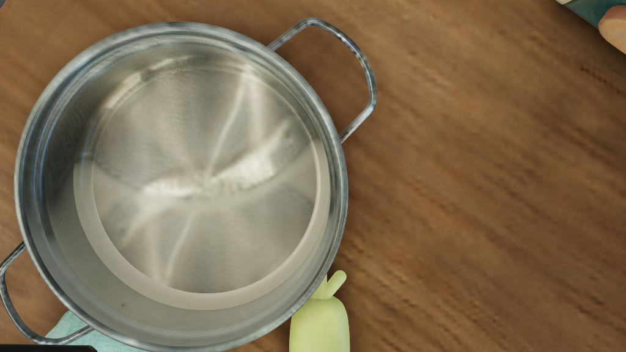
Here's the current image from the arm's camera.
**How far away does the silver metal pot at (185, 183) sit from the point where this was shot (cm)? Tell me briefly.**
Looks like 17.6 centimetres.

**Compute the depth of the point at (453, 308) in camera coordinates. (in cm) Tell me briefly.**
Roughly 18.0 centimetres.

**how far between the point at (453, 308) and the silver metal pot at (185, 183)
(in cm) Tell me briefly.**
Looks like 10.7 centimetres.

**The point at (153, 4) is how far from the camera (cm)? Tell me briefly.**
Roughly 17.3 centimetres from the viewpoint.

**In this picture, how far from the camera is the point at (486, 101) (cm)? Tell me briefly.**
About 17.4 centimetres.

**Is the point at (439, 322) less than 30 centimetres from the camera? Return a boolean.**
true

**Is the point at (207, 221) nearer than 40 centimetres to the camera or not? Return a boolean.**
true

